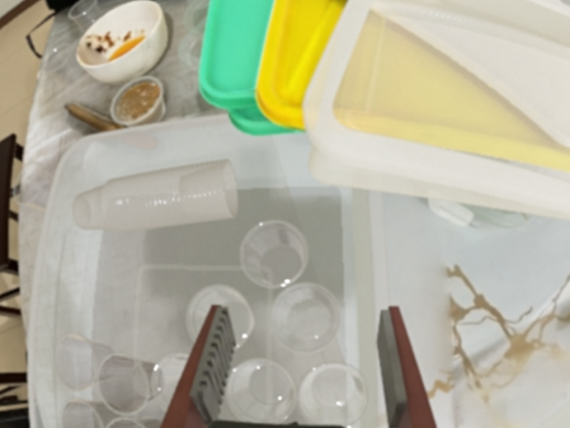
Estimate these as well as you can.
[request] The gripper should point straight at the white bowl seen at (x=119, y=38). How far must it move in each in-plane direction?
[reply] 0.233 metres left, then 0.128 metres up
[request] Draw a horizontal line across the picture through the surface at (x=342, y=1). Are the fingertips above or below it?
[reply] below
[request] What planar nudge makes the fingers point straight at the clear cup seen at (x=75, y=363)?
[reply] 0.191 metres left, then 0.105 metres down
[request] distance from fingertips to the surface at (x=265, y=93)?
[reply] ~0.126 metres
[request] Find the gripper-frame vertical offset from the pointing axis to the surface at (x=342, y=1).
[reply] 0.130 metres up
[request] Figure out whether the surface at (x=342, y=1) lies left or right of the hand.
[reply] right
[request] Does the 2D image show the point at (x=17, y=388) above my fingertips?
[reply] no
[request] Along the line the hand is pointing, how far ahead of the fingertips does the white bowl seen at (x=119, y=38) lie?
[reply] ~0.301 metres
